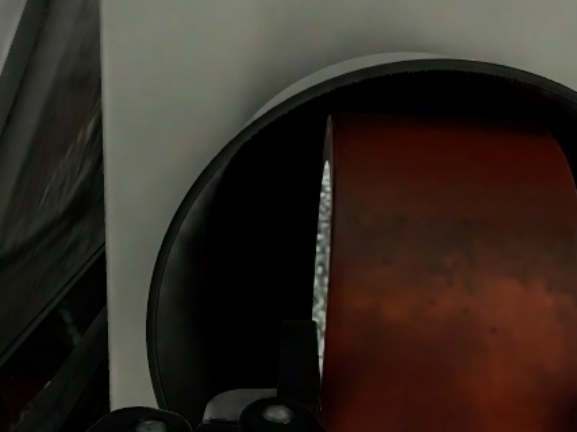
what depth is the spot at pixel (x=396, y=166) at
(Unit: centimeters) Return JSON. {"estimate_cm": 15.5}
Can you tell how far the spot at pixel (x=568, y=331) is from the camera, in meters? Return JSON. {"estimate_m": 0.140}
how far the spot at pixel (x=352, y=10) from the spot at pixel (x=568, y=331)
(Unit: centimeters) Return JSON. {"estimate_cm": 13.3}
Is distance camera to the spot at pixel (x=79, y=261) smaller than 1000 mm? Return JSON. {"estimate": true}
